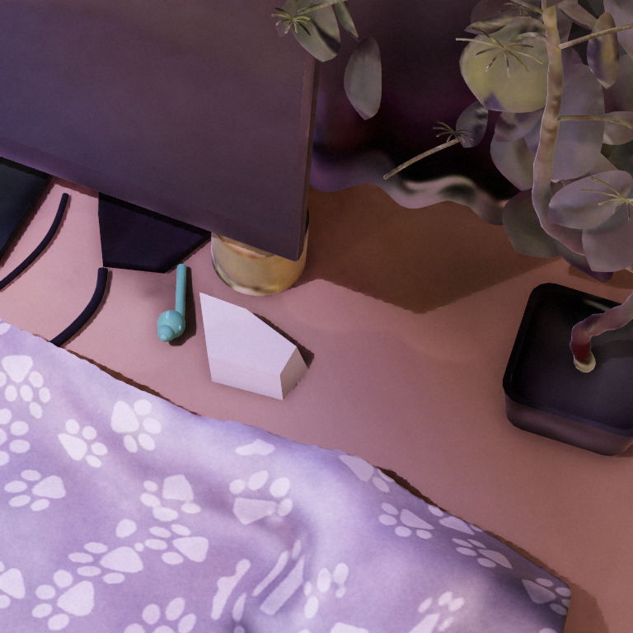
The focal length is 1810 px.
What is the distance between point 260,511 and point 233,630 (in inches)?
2.91

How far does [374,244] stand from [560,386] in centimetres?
16.7

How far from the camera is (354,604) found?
3.336 ft

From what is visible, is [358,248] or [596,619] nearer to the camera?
[596,619]

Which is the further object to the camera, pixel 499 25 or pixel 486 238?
pixel 486 238

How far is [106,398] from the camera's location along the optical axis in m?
1.075

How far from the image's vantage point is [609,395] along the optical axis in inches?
43.70

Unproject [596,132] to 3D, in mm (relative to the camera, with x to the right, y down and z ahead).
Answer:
(138, -91, 897)

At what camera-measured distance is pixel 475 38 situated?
829 millimetres

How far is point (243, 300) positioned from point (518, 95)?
1.208 ft

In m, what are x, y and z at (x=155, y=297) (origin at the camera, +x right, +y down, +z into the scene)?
(-0.104, -0.012, 1.167)

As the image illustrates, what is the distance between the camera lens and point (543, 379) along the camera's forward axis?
1.113 meters

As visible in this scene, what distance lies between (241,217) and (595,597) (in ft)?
1.007

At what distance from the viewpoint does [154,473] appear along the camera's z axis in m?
1.074

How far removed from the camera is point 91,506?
1084 mm

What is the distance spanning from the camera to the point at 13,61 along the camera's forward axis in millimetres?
1010

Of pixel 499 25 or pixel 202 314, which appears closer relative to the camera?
pixel 499 25
